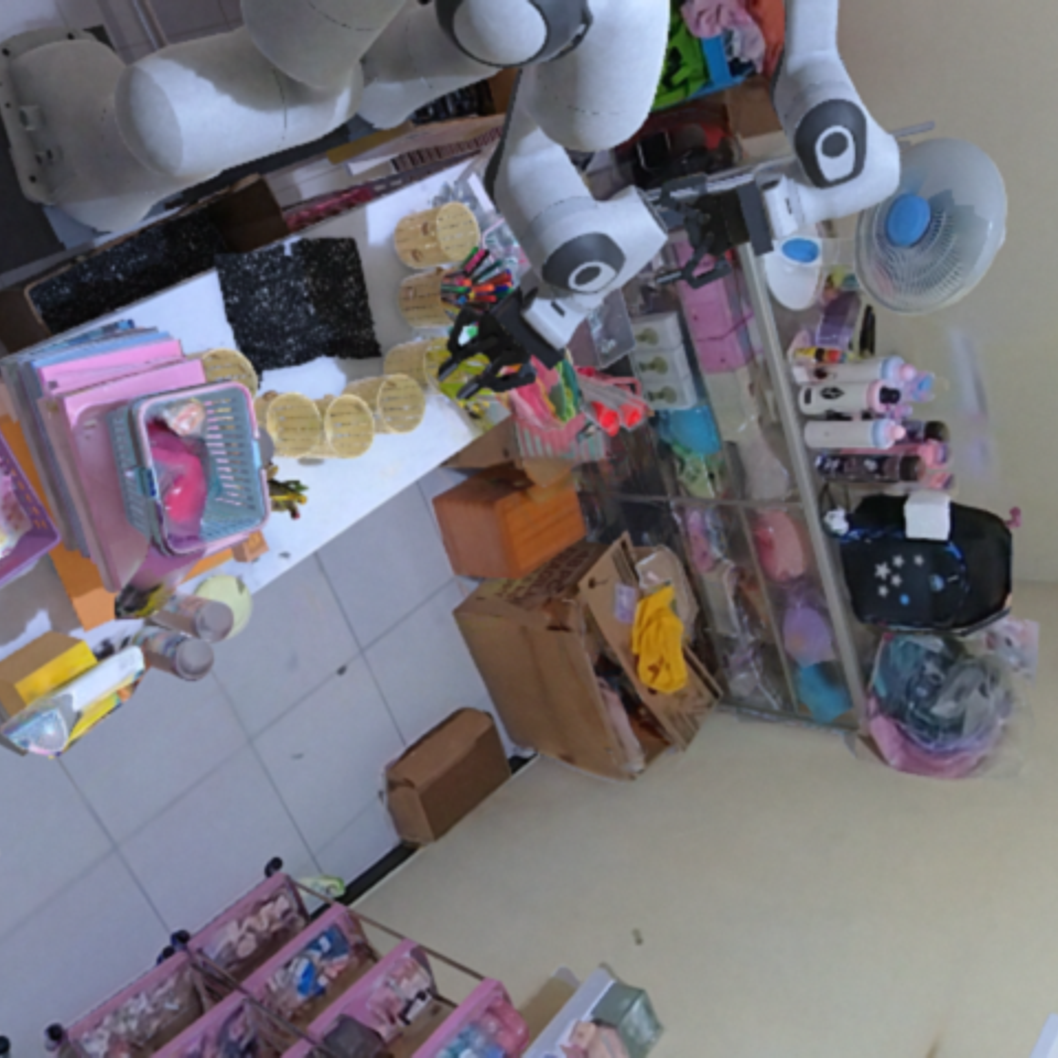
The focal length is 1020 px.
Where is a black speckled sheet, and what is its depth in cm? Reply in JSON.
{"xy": [331, 283], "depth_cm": 145.3}
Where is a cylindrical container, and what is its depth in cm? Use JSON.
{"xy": [181, 657], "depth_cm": 118.7}
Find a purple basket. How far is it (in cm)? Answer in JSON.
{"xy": [1, 569], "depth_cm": 97.7}
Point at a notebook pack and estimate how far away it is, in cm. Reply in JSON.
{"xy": [91, 530], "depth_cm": 106.0}
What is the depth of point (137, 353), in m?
1.105
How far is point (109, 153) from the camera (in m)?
1.062
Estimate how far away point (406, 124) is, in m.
1.721
